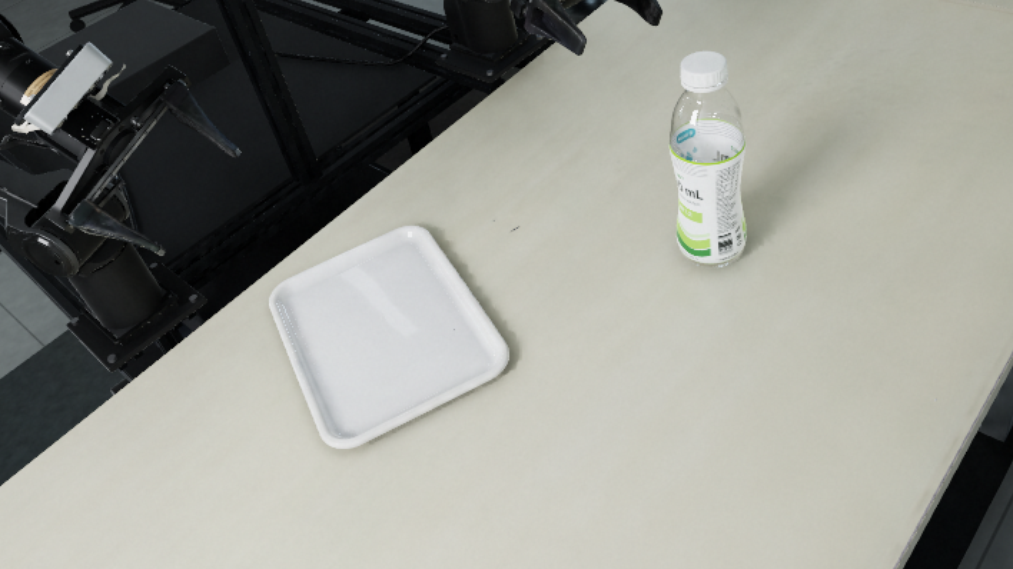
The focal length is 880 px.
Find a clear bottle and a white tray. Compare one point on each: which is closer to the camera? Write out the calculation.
Clear bottle: at (694, 142), depth ≈ 78.8 cm
White tray: at (364, 338), depth ≈ 91.1 cm
Comparison: 78.8 < 91.1
Answer: clear bottle
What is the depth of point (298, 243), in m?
1.41
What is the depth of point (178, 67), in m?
1.40
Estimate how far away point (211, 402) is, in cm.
89.1
